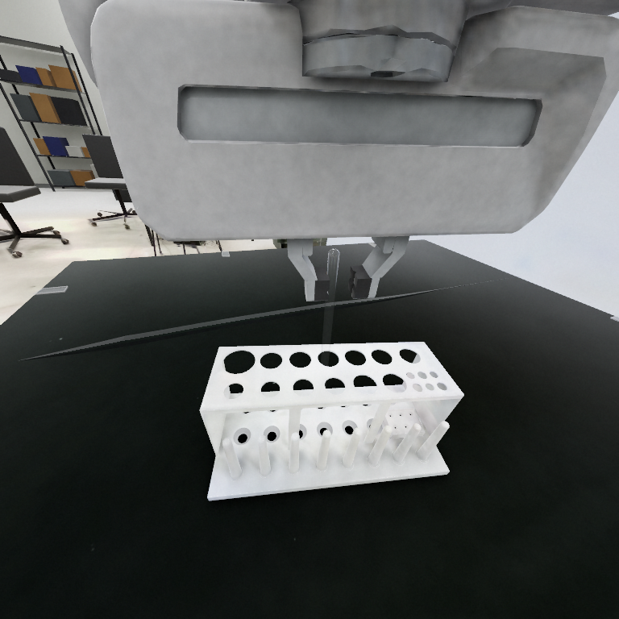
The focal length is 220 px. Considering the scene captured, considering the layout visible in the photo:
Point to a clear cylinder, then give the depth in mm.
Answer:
[329,312], 182 mm

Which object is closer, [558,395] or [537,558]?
[537,558]

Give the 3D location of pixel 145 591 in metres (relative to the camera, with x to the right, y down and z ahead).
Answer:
(-0.113, 0.194, 0.155)

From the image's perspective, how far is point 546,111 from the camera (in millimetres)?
90

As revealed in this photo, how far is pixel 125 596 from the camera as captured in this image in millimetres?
153

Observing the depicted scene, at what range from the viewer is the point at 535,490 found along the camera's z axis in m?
0.221

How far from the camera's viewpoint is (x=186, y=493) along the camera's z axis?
200 millimetres

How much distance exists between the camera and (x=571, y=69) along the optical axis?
0.079 meters

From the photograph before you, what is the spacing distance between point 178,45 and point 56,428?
34.8cm

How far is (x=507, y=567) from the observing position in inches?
6.95

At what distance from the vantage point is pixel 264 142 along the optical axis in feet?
0.290

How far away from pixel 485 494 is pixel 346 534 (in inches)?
5.56

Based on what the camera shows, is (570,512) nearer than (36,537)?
No

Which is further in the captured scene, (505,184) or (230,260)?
(230,260)

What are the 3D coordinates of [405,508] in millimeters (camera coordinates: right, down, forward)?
(87, 179, 202)

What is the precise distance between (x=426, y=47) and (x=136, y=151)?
104mm

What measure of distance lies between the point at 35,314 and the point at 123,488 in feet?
1.237

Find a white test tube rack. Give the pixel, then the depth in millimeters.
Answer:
(427, 396), 199 millimeters

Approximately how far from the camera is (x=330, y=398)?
0.190 m
